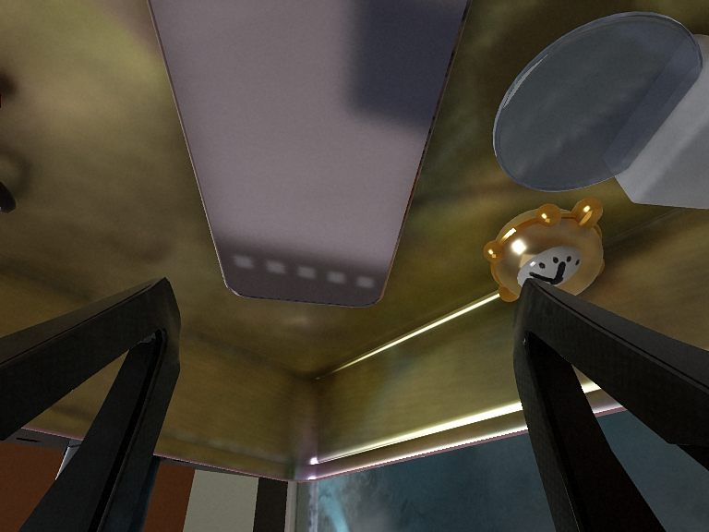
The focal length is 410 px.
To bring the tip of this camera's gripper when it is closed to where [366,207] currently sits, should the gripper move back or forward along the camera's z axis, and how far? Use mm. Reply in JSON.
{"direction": "forward", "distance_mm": 49}

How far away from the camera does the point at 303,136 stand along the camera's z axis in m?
0.122

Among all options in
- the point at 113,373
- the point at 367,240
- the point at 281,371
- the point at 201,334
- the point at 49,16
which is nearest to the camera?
the point at 49,16

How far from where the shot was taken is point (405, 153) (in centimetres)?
12.8

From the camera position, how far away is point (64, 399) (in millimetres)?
178

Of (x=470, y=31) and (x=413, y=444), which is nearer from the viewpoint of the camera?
(x=470, y=31)

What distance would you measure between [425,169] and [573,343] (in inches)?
3.57

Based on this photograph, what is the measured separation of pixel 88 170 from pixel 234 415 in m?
0.151

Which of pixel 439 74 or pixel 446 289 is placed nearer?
pixel 439 74

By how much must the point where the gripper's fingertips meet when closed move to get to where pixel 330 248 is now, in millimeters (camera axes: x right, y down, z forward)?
(-7, -15, 66)

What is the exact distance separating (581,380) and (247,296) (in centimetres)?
14.4

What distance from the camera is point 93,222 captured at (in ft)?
0.533

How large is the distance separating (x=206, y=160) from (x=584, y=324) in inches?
4.41

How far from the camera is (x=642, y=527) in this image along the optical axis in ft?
0.226

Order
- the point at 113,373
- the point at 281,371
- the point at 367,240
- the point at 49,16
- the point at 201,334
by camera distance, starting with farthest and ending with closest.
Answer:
the point at 281,371 > the point at 201,334 > the point at 113,373 > the point at 367,240 > the point at 49,16

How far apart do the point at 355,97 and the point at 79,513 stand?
0.360 feet

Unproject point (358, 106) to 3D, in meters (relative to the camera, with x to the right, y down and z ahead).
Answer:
(0.001, -0.045, 0.115)

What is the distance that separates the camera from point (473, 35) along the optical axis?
0.112m

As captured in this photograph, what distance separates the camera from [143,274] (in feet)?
0.620

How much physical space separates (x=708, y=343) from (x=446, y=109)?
0.120 meters

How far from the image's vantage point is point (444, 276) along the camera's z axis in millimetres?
196

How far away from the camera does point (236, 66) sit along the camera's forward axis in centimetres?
10.6

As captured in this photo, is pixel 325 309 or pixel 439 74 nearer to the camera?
pixel 439 74

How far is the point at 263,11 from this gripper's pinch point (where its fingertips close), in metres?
0.071

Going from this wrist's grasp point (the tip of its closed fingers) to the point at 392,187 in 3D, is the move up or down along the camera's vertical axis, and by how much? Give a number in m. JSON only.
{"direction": "up", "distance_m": 0.035}

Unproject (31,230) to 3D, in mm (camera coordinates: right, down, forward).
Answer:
(-130, -14, 165)

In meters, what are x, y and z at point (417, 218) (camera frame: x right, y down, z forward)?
(0.026, -0.019, 0.166)
